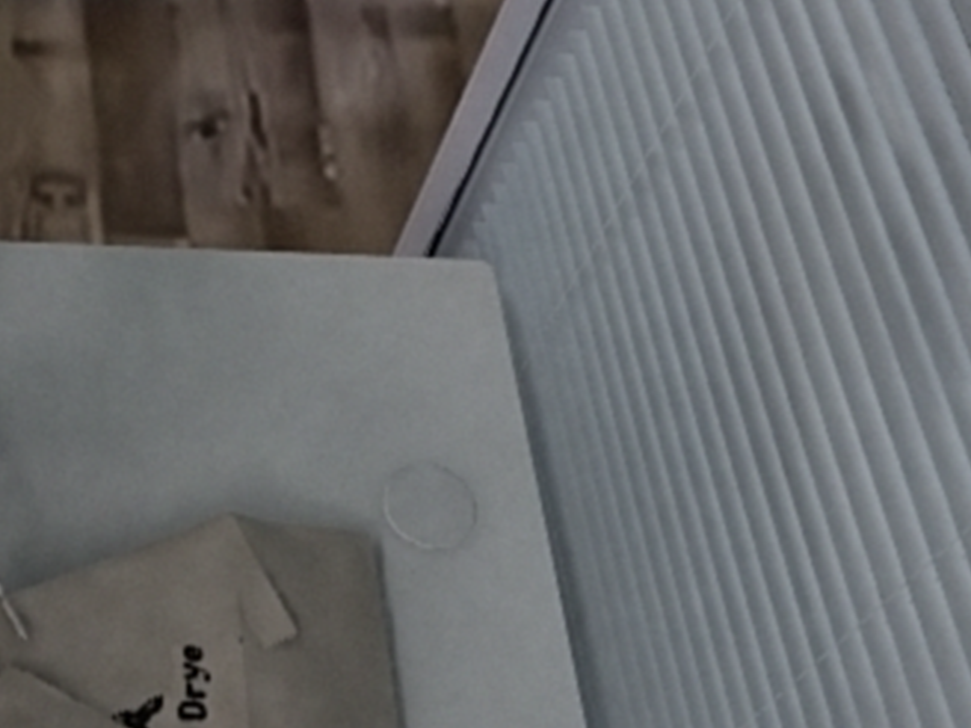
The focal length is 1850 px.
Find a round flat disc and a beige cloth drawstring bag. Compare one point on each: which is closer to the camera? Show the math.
Round flat disc: pixel (421, 501), depth: about 118.3 cm
Beige cloth drawstring bag: pixel (158, 688), depth: about 103.2 cm
Compare the depths: 103.2 < 118.3
Answer: beige cloth drawstring bag
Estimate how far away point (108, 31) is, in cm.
238.2
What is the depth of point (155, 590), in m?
1.059
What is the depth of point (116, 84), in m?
2.337
